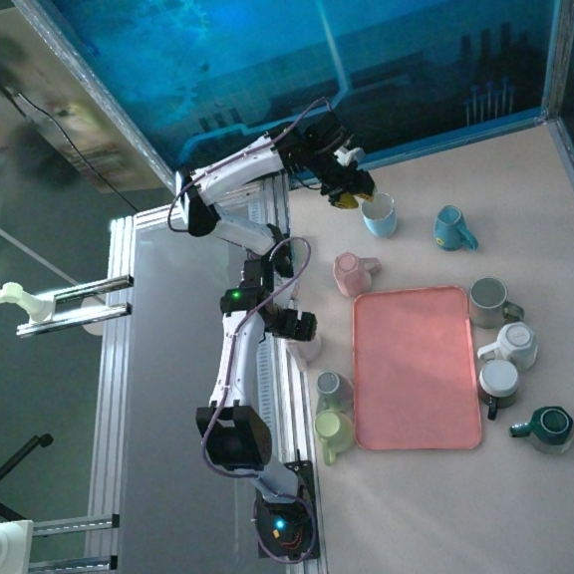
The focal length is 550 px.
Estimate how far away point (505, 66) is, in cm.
133.0
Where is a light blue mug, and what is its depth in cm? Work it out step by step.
Pixel: (376, 211)
Edge pixels: (368, 227), (393, 199)
Size in the image = sqrt((393 - 368)^2 + (227 - 199)^2) = 38 px
Real size ≈ 9.1 cm
Depth = focal length * real size / size in the image = 550 * 9.1 / 38 = 131.7 cm
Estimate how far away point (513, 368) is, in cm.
109.0
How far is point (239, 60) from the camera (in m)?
1.26
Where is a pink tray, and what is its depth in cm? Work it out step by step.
Pixel: (408, 372)
Edge pixels: (410, 289), (419, 450)
Size in the image = sqrt((419 - 410)^2 + (450 - 289)^2) = 161 px
Real size ≈ 37.9 cm
Depth = focal length * real size / size in the image = 550 * 37.9 / 161 = 129.5 cm
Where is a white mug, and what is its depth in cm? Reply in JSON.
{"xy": [520, 352], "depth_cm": 110.1}
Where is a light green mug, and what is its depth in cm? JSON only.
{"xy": [335, 436], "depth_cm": 114.7}
